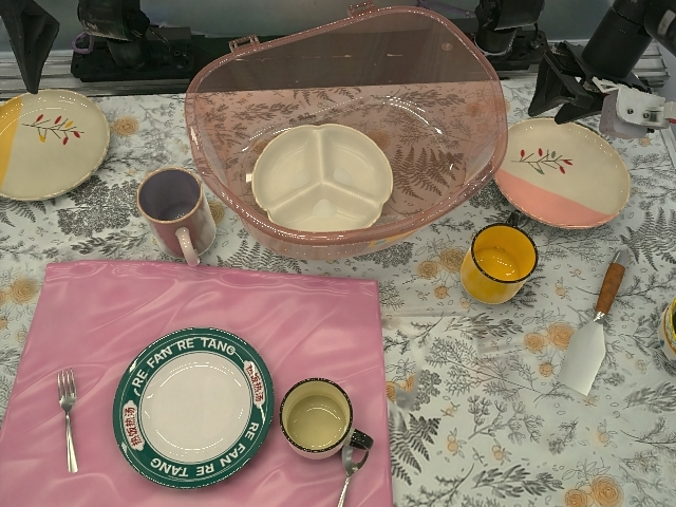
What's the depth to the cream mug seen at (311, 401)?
30.5 inches.
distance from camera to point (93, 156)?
36.8 inches.
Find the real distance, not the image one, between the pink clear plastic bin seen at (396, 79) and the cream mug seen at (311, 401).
21.0 inches.
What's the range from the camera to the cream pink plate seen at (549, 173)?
35.7 inches.
